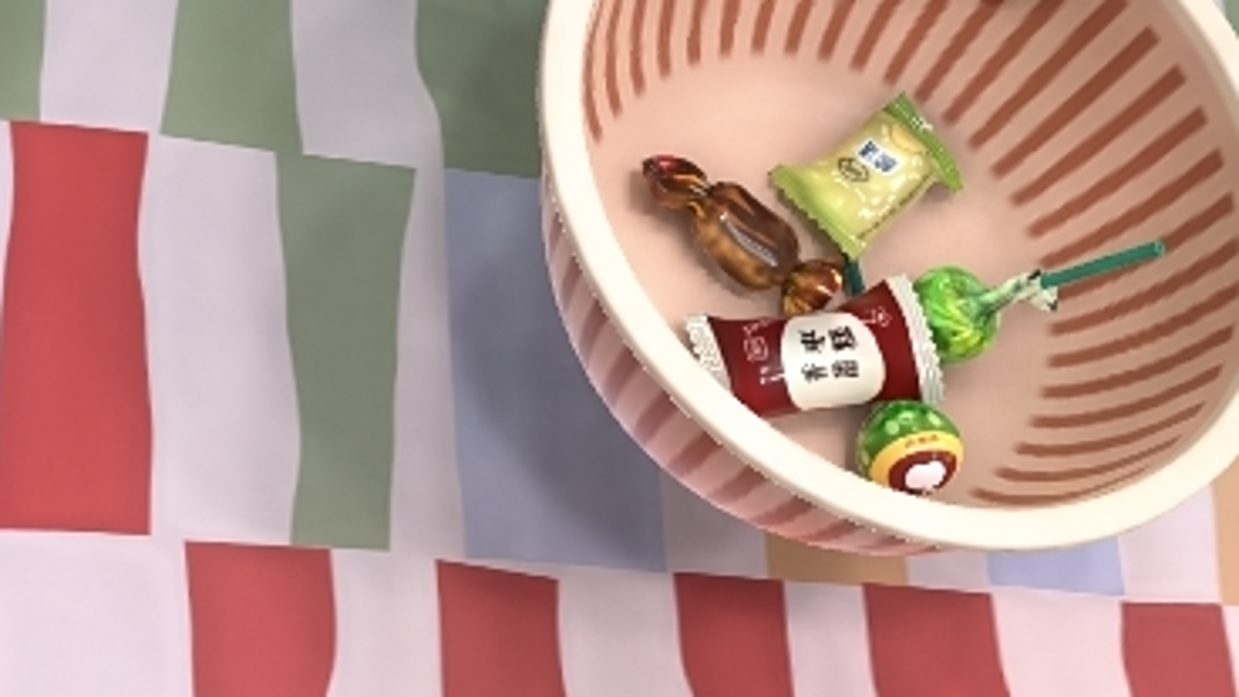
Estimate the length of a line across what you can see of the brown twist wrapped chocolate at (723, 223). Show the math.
Physical span ≈ 5.7 cm
Endpoints: (643, 167), (831, 298)
Apparent span = √((831 − 643)² + (298 − 167)²) = 229 px
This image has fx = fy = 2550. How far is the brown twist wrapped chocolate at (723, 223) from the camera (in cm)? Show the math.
Depth = focal length × physical span ÷ apparent span = 2550 × 5.7 ÷ 229 = 63.5 cm
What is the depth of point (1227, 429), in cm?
57.9
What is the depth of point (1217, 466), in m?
0.573
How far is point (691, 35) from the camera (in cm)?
65.1
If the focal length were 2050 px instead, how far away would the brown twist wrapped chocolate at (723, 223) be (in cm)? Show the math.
Depth = focal length × physical span ÷ apparent span = 2050 × 5.7 ÷ 229 = 51.0 cm
